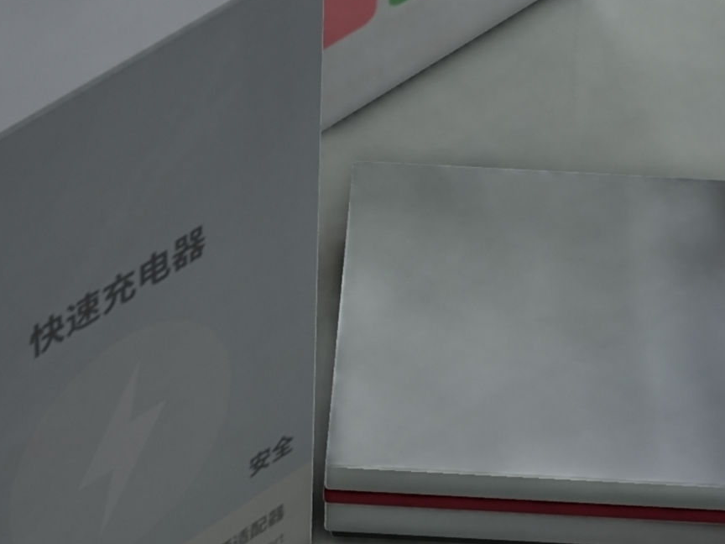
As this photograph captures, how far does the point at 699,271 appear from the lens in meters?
0.695

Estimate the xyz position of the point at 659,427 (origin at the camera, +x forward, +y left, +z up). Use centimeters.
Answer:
(66.9, -4.6, -2.4)

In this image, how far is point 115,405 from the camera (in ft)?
2.008

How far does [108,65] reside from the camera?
0.572m

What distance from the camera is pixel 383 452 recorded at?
66.3 cm

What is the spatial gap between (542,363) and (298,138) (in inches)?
3.32

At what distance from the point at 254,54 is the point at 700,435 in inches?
4.51

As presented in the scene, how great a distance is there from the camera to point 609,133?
2.450ft

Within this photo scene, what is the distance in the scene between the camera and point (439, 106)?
75.1 cm

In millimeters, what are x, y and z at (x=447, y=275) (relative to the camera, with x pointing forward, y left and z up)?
(693, -14, -1)

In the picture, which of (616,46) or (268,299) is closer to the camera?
(268,299)

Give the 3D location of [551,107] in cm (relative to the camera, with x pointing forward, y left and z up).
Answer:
(75.2, -3.3, 2.9)

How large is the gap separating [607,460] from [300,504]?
4.7 cm

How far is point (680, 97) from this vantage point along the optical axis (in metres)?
0.754

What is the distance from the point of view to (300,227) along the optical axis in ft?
2.043

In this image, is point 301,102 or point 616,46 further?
point 616,46

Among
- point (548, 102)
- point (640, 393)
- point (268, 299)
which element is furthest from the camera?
point (548, 102)

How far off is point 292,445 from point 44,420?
0.060 m

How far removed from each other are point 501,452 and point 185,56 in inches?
4.32

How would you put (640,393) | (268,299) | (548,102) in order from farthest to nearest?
(548,102), (640,393), (268,299)

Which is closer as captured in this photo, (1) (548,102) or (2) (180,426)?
(2) (180,426)

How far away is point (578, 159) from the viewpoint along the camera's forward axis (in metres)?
0.742

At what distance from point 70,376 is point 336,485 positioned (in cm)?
7.5
